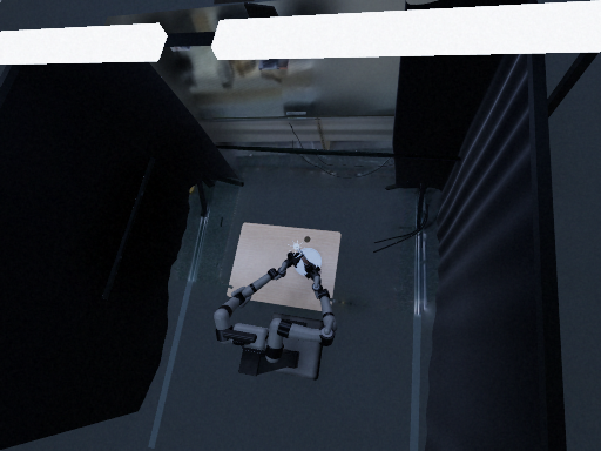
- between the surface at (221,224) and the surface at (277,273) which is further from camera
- The surface at (221,224).
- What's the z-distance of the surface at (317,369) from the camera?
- Approx. 9.5 ft.
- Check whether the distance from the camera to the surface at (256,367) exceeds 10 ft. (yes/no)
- No.
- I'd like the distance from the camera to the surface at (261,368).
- Approx. 6.5 ft.
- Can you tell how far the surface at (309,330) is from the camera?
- Approx. 5.9 ft.
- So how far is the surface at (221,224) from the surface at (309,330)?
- Approx. 6.9 ft.
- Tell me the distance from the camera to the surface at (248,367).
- Approx. 6.3 ft.
